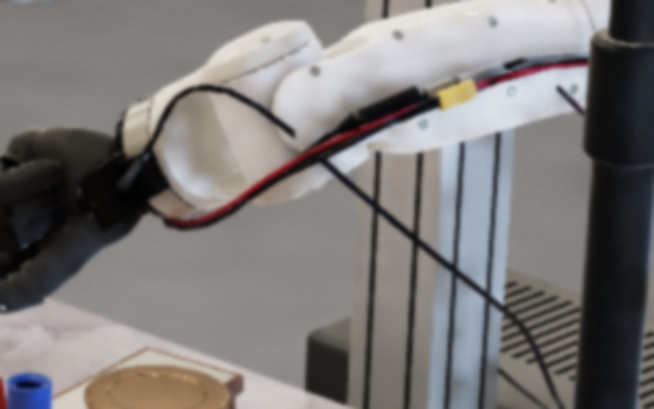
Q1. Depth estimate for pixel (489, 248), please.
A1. ~2.50 meters

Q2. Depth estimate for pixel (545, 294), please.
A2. ~2.85 meters

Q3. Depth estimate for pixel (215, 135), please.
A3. ~1.94 meters

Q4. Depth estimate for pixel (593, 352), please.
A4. ~1.21 meters

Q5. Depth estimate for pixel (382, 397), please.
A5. ~2.53 meters

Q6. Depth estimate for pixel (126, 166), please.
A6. ~1.89 meters

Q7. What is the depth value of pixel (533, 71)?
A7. ~1.87 meters

